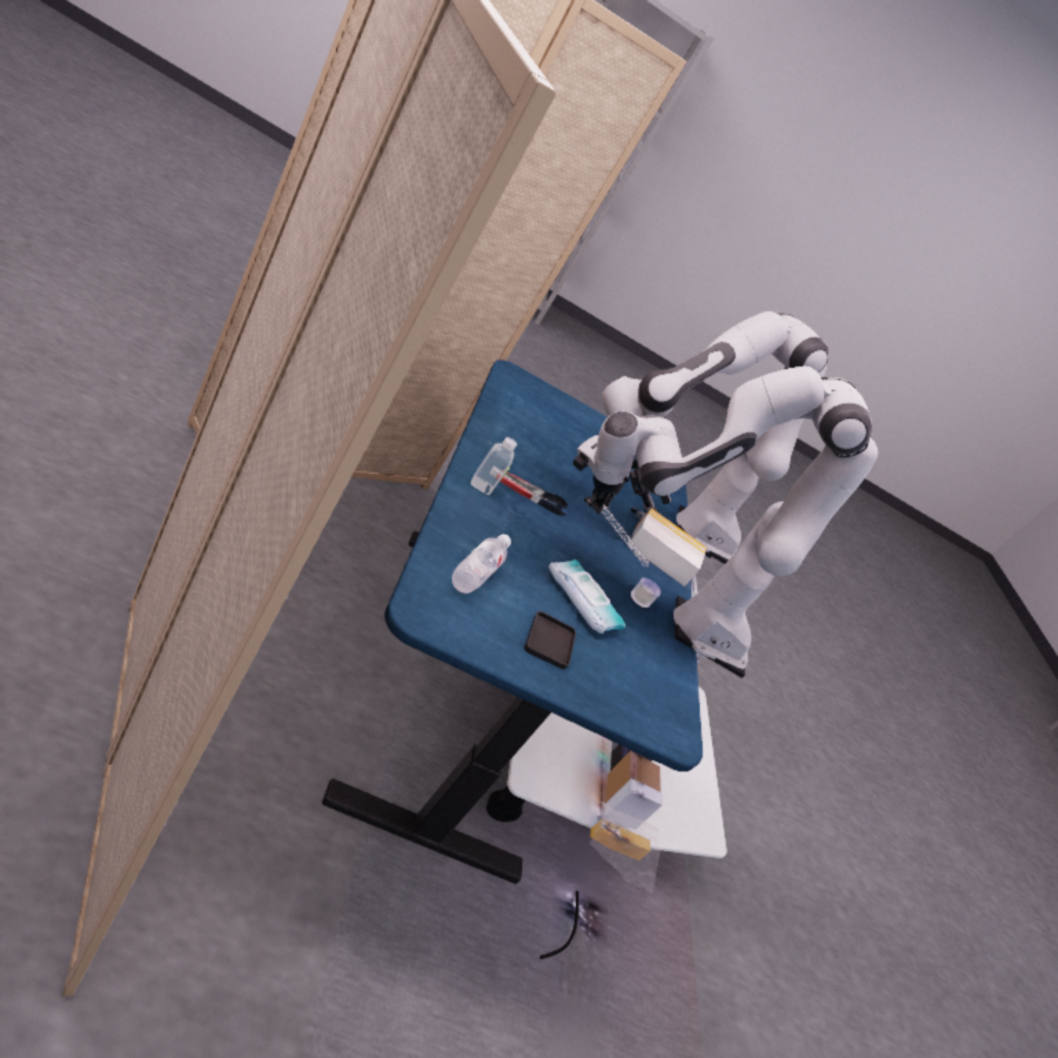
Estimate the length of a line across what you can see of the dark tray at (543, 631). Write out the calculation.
Actual span: about 10.8 cm
Edge pixels: (529, 629), (573, 650)
Apparent span = sqrt((573 - 529)^2 + (650 - 629)^2) = 49 px
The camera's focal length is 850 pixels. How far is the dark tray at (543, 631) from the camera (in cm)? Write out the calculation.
Distance = focal length * actual span / apparent span = 850 * 10.8 / 49 = 187.3 cm
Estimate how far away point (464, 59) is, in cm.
89.3
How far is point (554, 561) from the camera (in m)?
2.067
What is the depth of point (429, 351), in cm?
285.4
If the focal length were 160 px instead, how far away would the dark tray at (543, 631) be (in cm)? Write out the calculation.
Distance = focal length * actual span / apparent span = 160 * 10.8 / 49 = 35.3 cm
